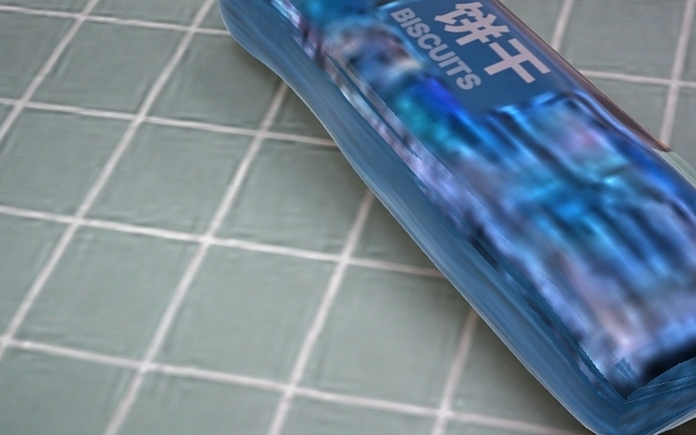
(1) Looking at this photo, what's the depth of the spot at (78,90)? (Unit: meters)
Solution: about 0.482 m
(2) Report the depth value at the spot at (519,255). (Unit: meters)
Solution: about 0.360 m
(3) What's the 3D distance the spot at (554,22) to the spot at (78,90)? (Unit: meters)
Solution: about 0.151 m
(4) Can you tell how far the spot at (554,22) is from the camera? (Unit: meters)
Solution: about 0.495 m
